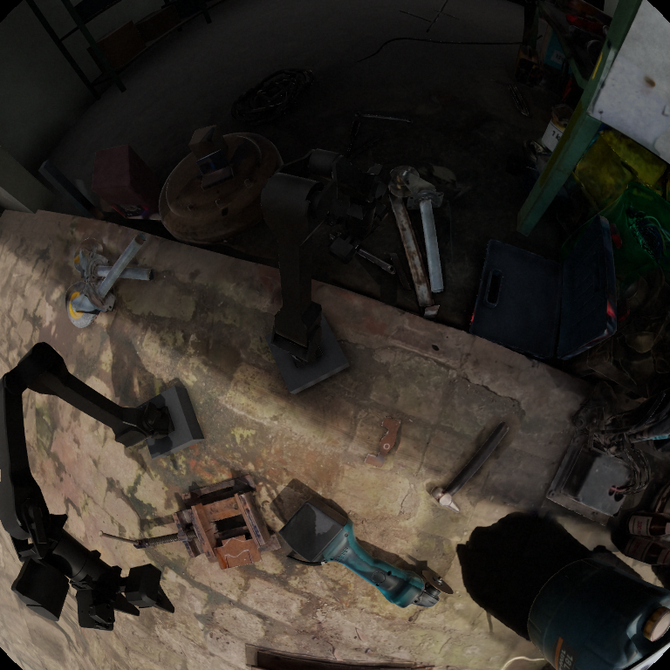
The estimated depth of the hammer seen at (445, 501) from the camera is 0.584 meters.
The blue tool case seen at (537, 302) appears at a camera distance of 0.732 meters.
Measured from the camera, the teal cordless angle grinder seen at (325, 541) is 0.541 meters away.
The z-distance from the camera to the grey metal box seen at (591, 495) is 0.469 meters.
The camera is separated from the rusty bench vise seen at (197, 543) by 0.593 meters.
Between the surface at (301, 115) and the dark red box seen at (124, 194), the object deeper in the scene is the surface at (301, 115).
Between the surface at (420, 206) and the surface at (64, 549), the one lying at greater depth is the surface at (420, 206).
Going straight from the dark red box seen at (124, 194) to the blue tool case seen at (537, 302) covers 1.310 meters.
